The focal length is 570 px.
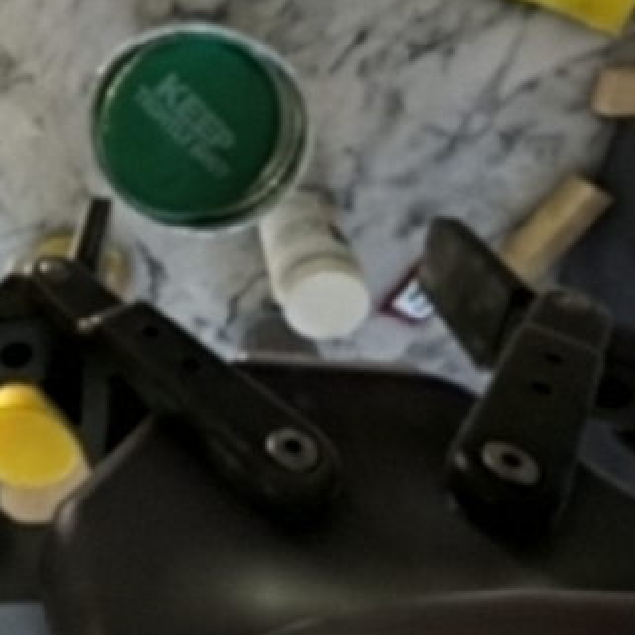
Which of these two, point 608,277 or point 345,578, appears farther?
point 608,277

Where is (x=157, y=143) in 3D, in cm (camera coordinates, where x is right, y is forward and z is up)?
(-6.8, 22.9, 7.3)

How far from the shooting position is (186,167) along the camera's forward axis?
0.797ft

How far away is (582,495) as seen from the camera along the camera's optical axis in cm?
9.3

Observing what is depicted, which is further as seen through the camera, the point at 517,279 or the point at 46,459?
the point at 46,459

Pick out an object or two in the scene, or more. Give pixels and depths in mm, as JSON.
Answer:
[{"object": "green lid", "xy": [194, 91], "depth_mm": 225}]

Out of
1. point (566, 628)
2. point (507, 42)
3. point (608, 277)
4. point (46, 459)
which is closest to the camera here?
point (566, 628)

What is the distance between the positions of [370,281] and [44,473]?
0.839 feet

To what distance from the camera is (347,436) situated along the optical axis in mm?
90

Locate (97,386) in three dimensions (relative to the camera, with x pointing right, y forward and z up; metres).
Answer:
(-0.036, 0.092, -0.011)

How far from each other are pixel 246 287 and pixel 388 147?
138 millimetres

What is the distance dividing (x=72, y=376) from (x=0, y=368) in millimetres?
15

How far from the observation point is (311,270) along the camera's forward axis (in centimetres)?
31.8

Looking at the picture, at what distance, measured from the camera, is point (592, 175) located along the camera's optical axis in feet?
1.388

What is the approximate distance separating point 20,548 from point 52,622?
0.034 feet

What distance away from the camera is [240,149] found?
0.251 m

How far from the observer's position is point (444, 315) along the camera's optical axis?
162 millimetres

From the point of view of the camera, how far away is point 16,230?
1.192 feet
